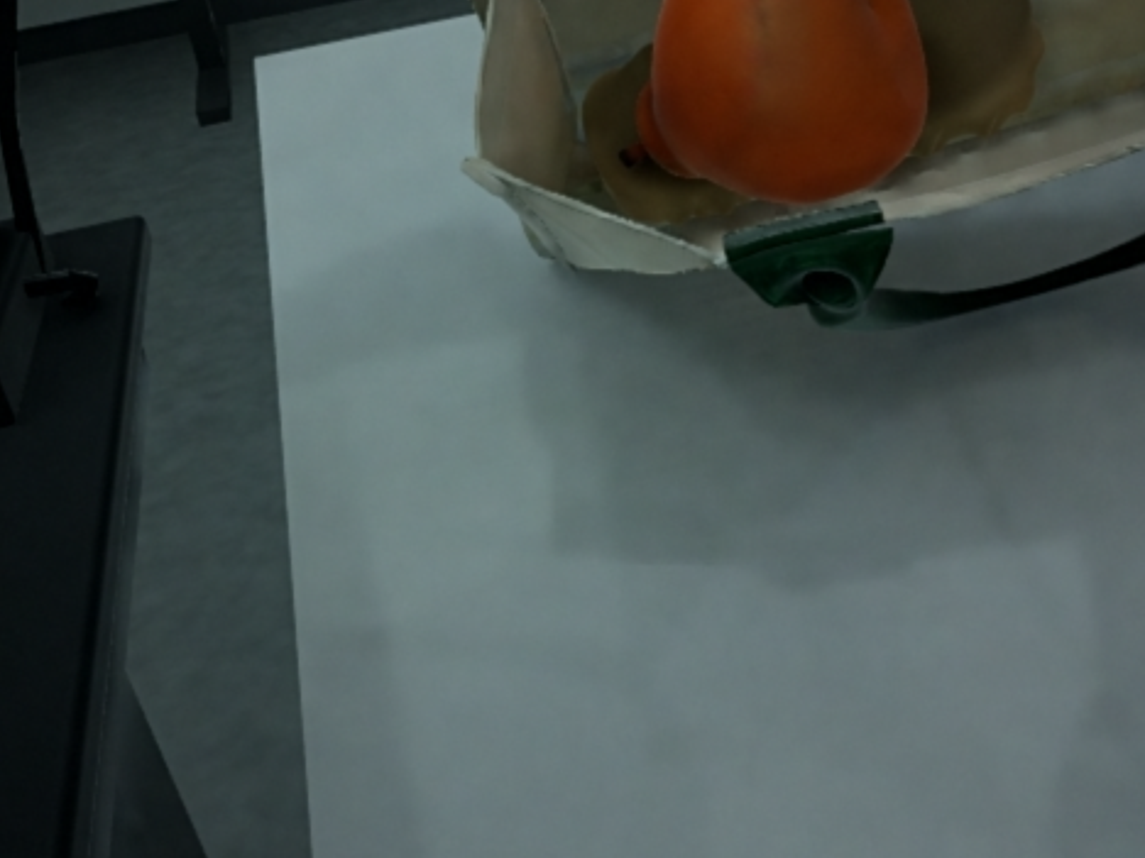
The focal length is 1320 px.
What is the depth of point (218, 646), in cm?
145.7
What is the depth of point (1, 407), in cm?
31.2
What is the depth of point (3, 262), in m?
0.353
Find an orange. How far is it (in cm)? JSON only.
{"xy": [784, 86], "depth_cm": 33.4}
